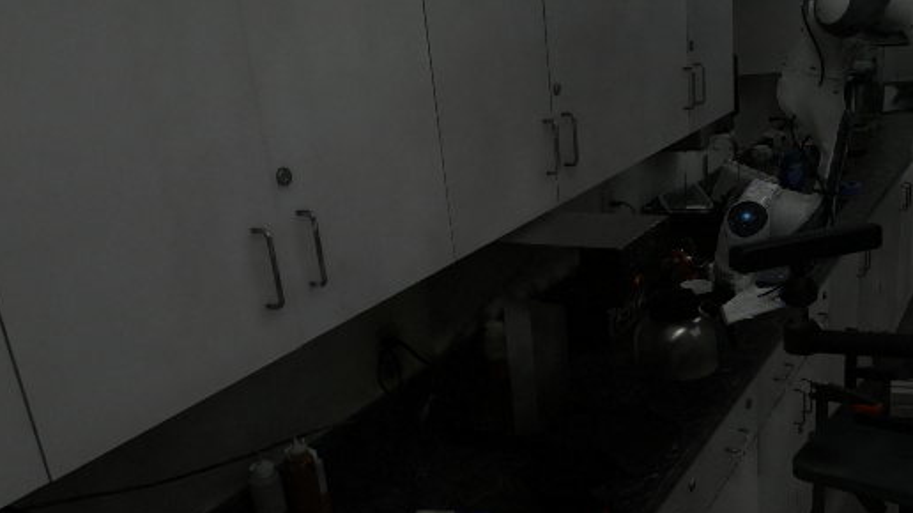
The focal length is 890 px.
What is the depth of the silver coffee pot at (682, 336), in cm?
178.0
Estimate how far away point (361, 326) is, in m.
1.856
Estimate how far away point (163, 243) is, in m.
1.022
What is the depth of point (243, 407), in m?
1.599
